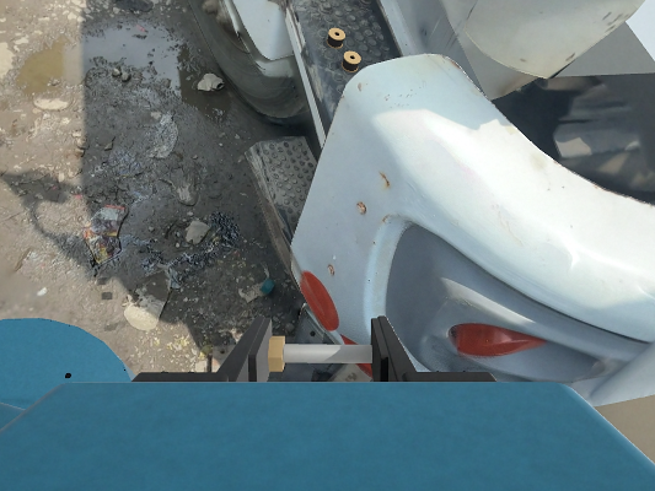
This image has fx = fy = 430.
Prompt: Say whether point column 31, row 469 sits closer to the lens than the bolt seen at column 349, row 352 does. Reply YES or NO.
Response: YES

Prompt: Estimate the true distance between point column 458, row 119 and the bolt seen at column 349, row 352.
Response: 22 centimeters

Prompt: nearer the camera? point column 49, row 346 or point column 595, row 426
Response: point column 595, row 426

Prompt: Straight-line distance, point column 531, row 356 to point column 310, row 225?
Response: 28 centimeters

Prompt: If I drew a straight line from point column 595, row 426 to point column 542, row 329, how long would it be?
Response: 30 centimeters

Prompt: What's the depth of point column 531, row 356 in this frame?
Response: 41 centimeters

